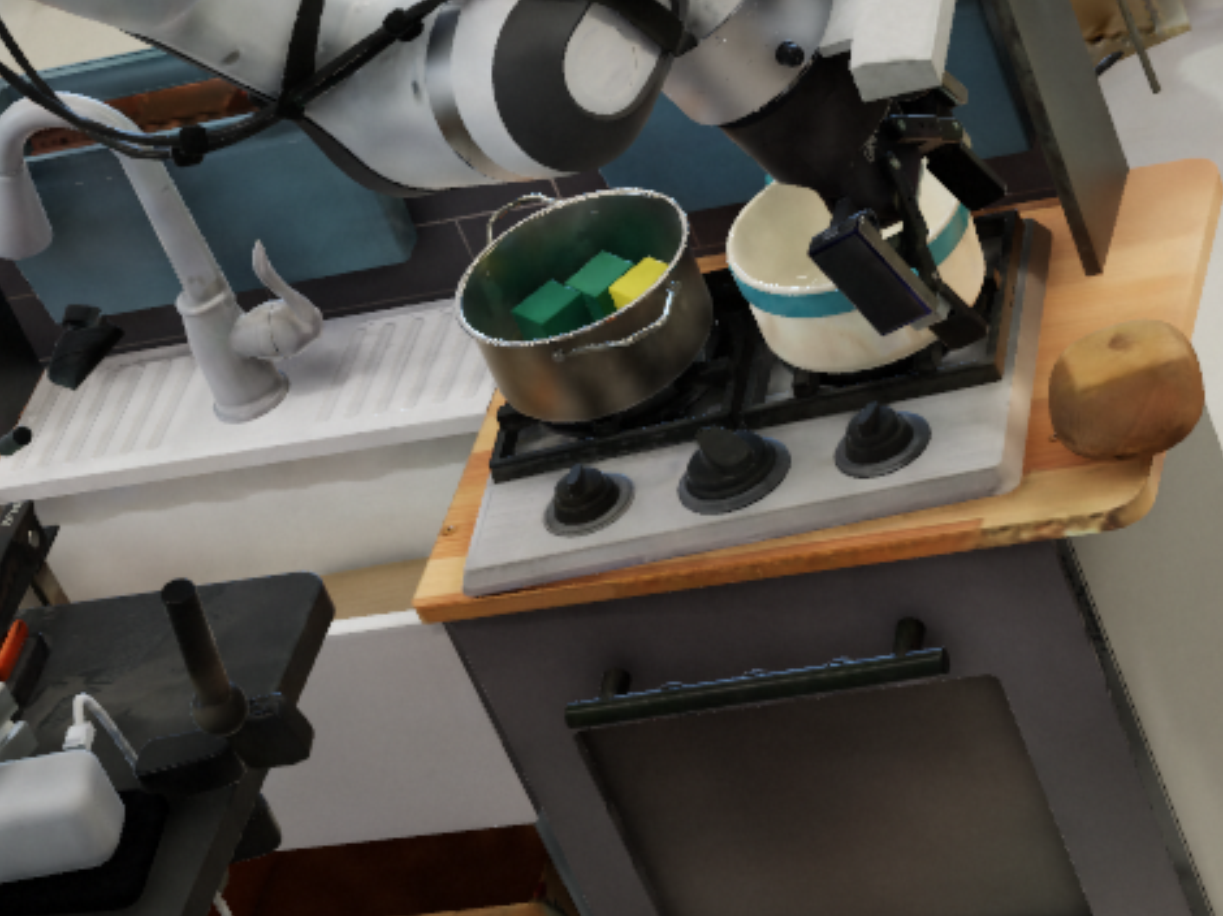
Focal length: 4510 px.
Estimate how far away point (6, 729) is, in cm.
209.5
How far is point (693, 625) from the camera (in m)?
2.321
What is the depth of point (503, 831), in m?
2.774
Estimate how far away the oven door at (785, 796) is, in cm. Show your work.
Actual span ≈ 32.3 cm
Opposite edges: (551, 828), (1131, 749)
Apparent span = √((1131 − 551)² + (828 − 749)²) = 585 px
Depth = focal length × actual span ÷ apparent span = 4510 × 32.3 ÷ 585 = 249.0 cm
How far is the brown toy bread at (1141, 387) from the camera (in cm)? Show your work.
Actual span ≈ 7.5 cm
Opposite edges: (1049, 411), (1201, 373)
Apparent span = √((1201 − 1049)² + (411 − 373)²) = 157 px
Depth = focal length × actual span ÷ apparent span = 4510 × 7.5 ÷ 157 = 215.4 cm
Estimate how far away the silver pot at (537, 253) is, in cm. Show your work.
Actual span ≈ 12.6 cm
Opposite edges: (468, 335), (699, 265)
Apparent span = √((699 − 468)² + (335 − 265)²) = 241 px
Depth = focal length × actual span ÷ apparent span = 4510 × 12.6 ÷ 241 = 235.8 cm
